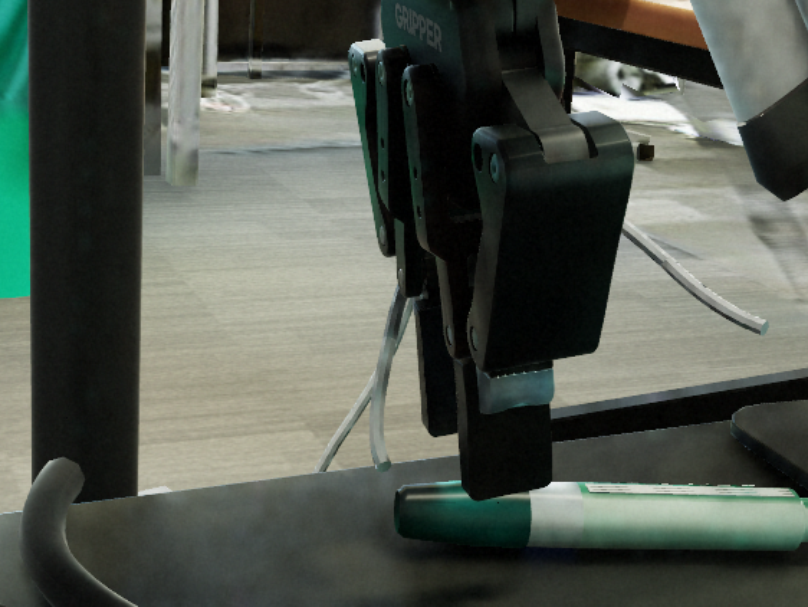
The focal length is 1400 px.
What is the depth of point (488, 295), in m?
0.29
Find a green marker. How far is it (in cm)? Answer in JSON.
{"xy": [729, 514], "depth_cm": 37.1}
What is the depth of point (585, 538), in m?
0.37
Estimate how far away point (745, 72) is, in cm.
37.8
